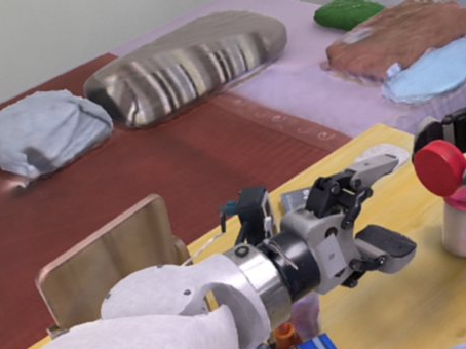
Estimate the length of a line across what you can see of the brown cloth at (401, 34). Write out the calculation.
True size ~ 41.1 cm
Endpoints: (338, 71), (457, 3)
Size in the image = sqrt((457 - 338)**2 + (71 - 3)**2) = 137 px
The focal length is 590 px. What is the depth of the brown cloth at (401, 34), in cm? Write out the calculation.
Distance = focal length * true size / size in the image = 590 * 41.1 / 137 = 177.0 cm
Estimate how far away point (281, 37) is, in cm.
195.0
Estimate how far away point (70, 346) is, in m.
0.34
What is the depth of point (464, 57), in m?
1.64
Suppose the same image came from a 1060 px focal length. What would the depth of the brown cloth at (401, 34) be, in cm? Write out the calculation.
Distance = focal length * true size / size in the image = 1060 * 41.1 / 137 = 318.0 cm
